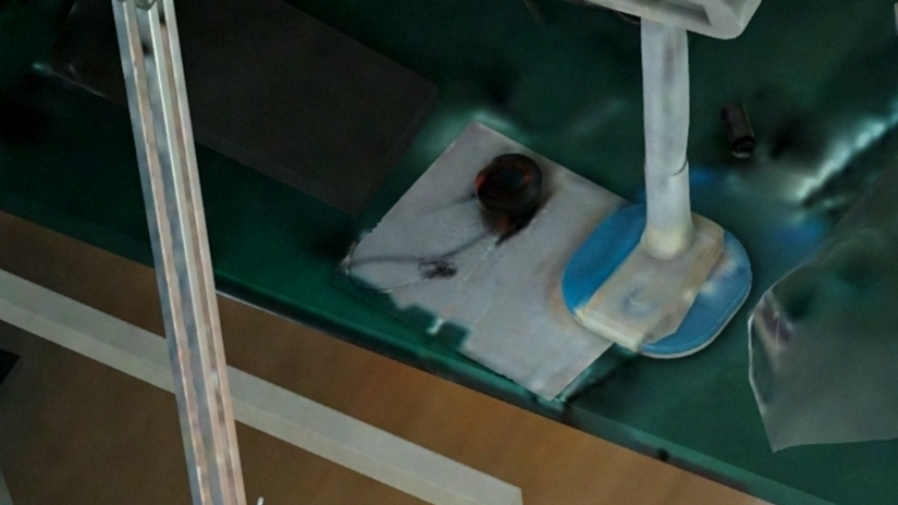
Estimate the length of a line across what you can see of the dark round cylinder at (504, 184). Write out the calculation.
Actual size ≈ 5.8 cm
Edge pixels: (475, 184), (543, 184)
Apparent size = 543 - 475 = 68 px
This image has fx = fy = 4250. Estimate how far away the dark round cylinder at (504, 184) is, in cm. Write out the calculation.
Distance from the camera = focal length · actual size / apparent size = 4250 · 5.8 / 68 = 362.5 cm
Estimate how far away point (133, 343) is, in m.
4.34
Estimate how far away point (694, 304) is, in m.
3.57
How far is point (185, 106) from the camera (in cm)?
286.3
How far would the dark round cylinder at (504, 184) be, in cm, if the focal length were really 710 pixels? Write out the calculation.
Distance from the camera = focal length · actual size / apparent size = 710 · 5.8 / 68 = 60.6 cm
